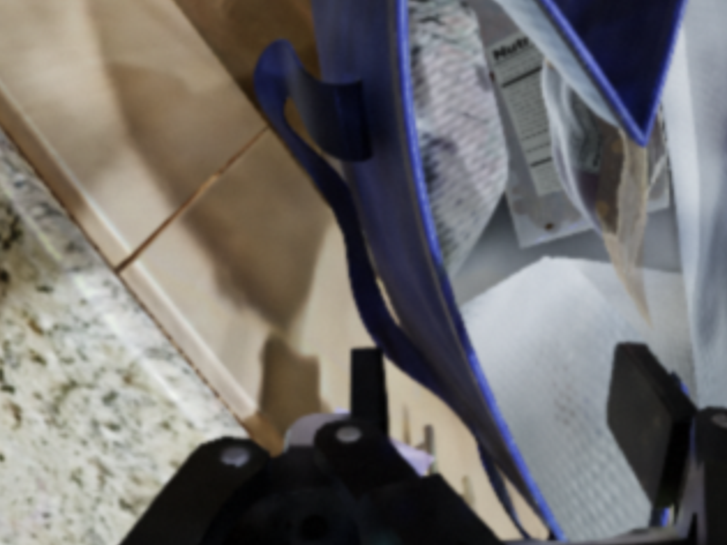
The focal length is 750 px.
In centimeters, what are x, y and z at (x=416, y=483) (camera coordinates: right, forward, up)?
(0.7, 9.9, -2.9)

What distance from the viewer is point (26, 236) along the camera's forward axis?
1.240 ft

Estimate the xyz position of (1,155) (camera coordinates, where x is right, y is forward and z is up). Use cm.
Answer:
(-19.6, 37.2, 6.8)

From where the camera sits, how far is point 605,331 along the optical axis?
31.4 cm

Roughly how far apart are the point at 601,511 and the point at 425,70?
30.6cm

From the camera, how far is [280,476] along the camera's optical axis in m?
0.117

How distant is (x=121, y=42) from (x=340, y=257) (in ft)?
1.431

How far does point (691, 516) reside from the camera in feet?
0.330

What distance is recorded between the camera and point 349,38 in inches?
10.86

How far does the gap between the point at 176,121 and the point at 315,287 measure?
0.243 m

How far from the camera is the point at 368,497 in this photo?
0.097 meters

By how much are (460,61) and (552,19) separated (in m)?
0.297

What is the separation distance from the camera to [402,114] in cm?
19.0

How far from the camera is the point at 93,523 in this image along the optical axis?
1.443 ft

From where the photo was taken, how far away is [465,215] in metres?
0.515

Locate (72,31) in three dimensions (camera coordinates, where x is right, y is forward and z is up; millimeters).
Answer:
(-265, 633, 228)
